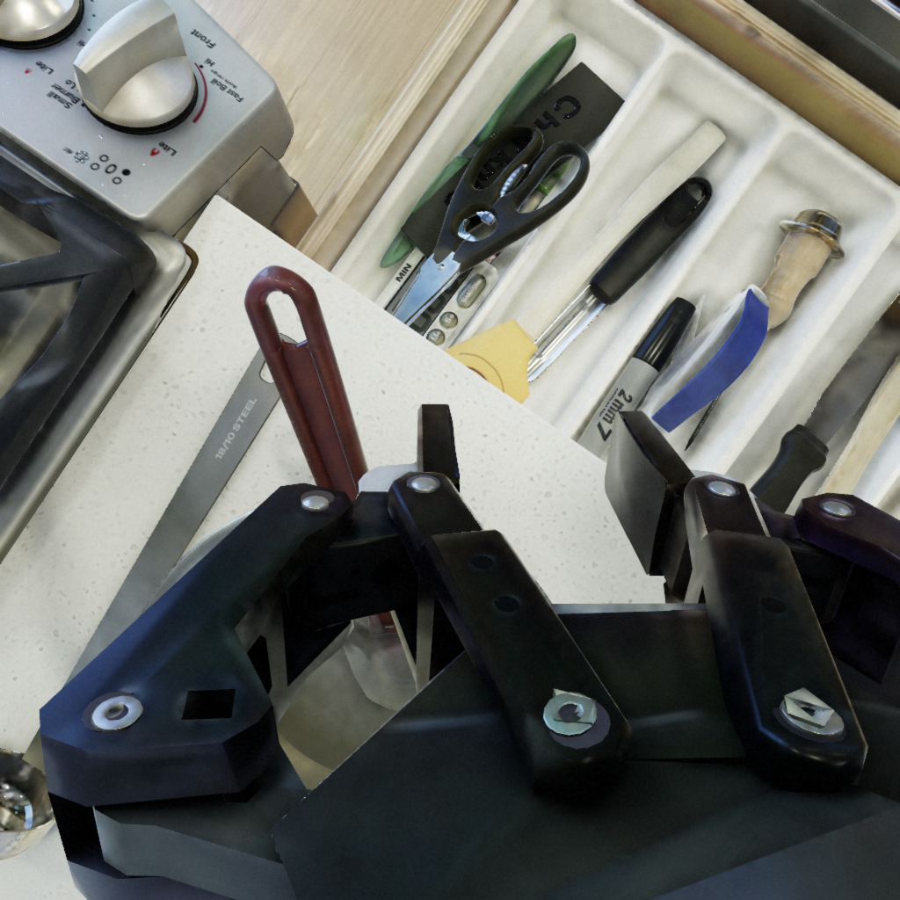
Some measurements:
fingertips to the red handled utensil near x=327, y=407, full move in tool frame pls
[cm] Left by 5.2 centimeters, then down by 1.1 centimeters, then forward by 5.1 centimeters
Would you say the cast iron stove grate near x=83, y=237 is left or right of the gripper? Left
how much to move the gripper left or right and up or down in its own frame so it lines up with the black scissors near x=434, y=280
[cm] Left by 0.7 centimeters, then down by 3.1 centimeters
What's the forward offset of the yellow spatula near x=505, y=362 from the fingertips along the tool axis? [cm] About 28.2 centimeters
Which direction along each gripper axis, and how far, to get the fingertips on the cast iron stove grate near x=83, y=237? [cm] Left by 16.9 centimeters, then up by 1.9 centimeters, then forward by 18.2 centimeters
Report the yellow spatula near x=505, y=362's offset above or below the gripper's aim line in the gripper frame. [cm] Down by 7.8 centimeters
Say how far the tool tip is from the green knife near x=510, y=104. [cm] About 40.7 centimeters
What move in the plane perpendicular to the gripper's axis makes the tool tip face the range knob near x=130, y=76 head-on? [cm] Left by 14.9 centimeters, then up by 8.4 centimeters
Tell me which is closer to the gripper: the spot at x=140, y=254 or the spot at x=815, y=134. The spot at x=140, y=254
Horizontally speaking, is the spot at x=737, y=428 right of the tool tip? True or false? True
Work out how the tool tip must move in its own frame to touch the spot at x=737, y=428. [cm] Right by 19.0 centimeters, then down by 12.1 centimeters, then forward by 26.3 centimeters
